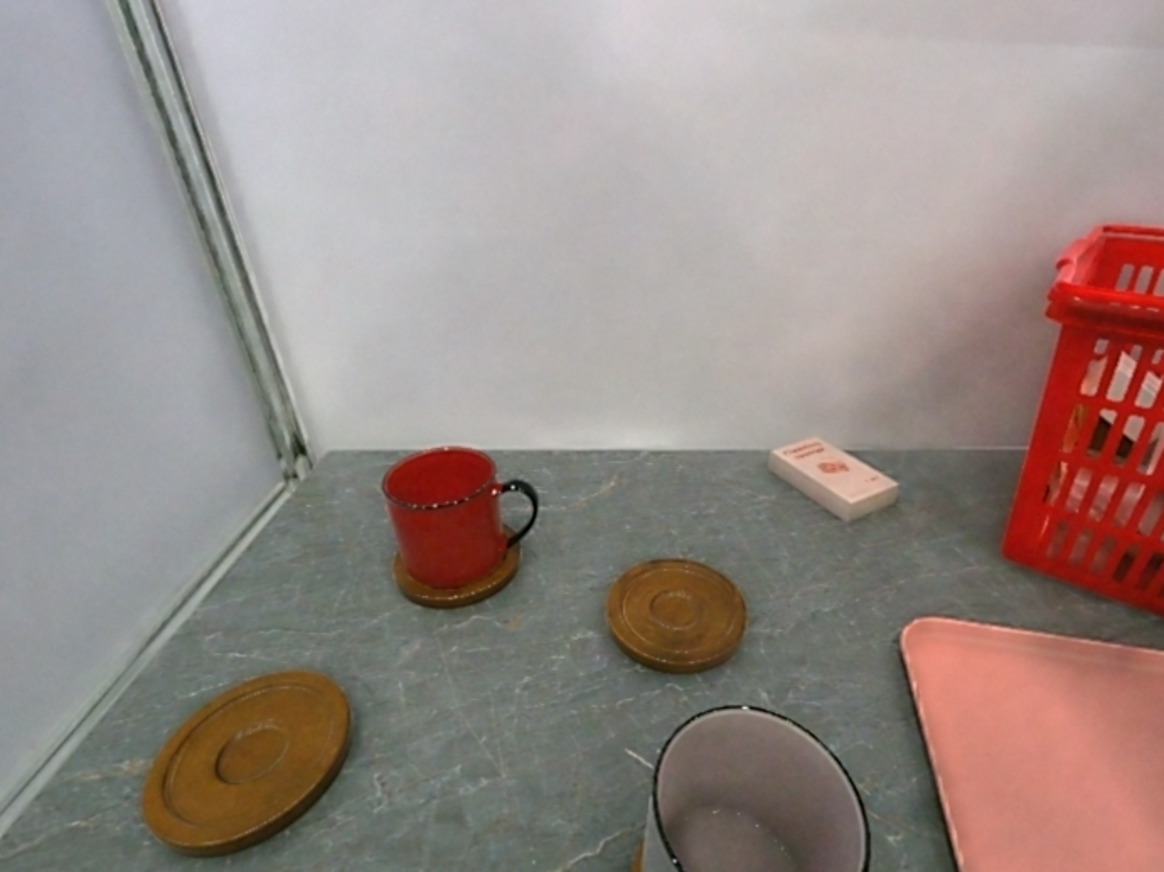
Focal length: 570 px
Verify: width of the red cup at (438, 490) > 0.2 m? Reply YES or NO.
NO
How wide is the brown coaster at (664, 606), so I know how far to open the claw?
0.108 m, roughly.
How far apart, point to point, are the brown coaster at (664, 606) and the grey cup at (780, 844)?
~0.182 m
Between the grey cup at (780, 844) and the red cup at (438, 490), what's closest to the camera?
The grey cup.
